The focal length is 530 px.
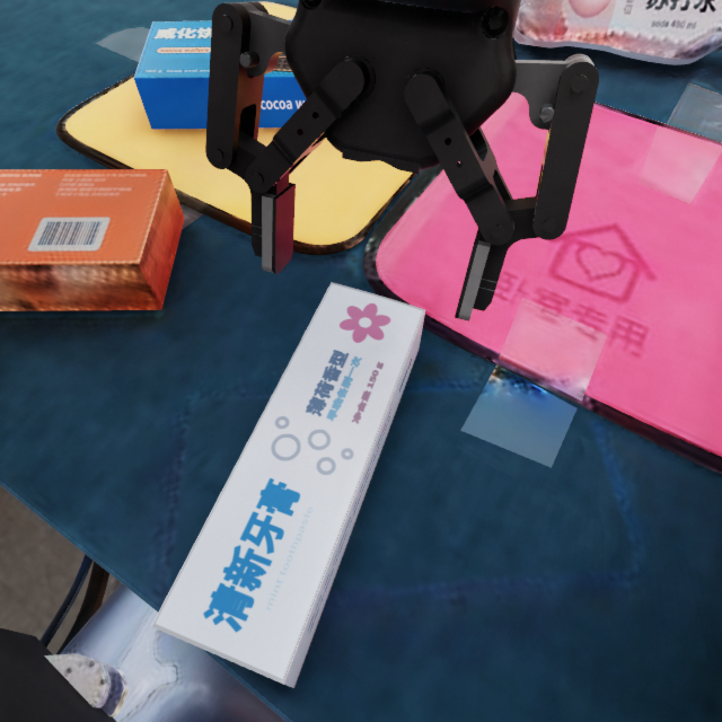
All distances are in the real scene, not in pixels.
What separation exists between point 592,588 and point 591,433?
0.274ft

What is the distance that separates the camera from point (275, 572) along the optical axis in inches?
8.56

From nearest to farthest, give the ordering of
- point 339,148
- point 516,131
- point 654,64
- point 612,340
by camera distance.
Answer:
point 339,148, point 612,340, point 516,131, point 654,64

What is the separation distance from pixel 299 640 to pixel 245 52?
0.224m

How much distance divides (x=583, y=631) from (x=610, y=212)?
0.958ft

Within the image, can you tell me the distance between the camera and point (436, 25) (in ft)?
0.570

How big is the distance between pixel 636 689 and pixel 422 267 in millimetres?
258

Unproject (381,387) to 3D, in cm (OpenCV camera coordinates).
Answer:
(1.1, 1.3, 26.7)

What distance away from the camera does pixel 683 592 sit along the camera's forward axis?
0.826 feet

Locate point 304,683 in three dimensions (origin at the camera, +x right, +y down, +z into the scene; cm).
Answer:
(-2.5, 14.0, 23.1)

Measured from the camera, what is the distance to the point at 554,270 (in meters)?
0.362

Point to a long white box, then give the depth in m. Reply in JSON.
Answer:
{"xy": [272, 606], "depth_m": 0.210}

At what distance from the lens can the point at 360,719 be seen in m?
0.224

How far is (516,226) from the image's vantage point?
20.7 centimetres

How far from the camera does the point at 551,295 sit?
350 mm

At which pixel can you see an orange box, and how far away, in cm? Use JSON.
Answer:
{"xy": [117, 255], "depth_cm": 31.2}

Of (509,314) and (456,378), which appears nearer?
(456,378)

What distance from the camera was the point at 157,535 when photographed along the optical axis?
10.44 inches

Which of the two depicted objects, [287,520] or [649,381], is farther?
[649,381]
